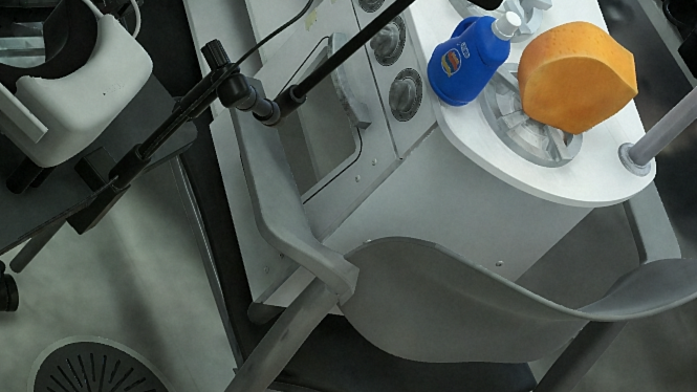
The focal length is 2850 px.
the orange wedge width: 0.12 meters.
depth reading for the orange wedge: 3.00 meters.
